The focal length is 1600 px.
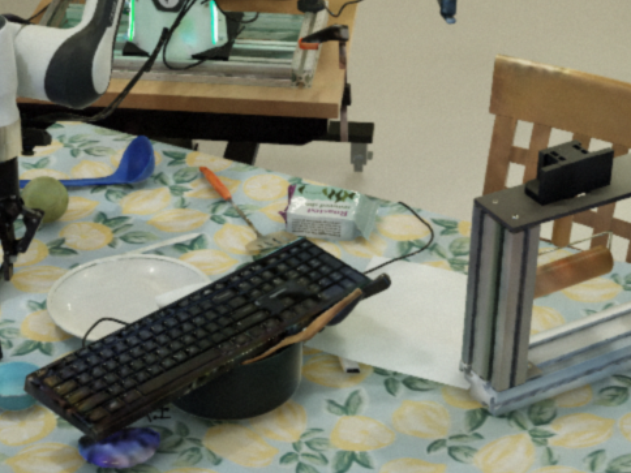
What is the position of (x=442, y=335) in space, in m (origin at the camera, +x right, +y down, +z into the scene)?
(0.164, 0.128, 2.059)

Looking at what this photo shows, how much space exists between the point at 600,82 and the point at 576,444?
643 mm

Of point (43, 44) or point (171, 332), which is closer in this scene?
point (171, 332)

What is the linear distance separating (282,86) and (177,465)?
1075 mm

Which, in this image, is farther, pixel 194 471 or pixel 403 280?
pixel 403 280

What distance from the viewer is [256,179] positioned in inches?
95.92

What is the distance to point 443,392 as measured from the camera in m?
1.965

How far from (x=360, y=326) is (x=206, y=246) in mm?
309

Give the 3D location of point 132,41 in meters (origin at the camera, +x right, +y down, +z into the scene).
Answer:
(-0.323, -0.345, 2.825)

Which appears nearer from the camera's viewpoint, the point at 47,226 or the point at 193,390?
the point at 193,390

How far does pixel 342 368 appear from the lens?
200.9cm

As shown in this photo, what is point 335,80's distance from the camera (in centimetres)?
280.2

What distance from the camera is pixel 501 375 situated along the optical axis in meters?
1.887

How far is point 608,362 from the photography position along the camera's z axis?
2.000 meters

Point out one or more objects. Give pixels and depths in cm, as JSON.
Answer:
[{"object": "black holder", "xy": [566, 160], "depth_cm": 182.2}, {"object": "slotted spatula", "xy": [205, 170], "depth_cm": 243.7}, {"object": "seaweed snack pack", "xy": [323, 210], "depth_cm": 227.8}, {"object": "black keyboard", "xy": [219, 319], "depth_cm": 191.2}]

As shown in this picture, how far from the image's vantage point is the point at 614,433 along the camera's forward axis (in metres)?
1.898

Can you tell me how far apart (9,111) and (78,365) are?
1.307 ft

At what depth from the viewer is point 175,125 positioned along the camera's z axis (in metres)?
2.781
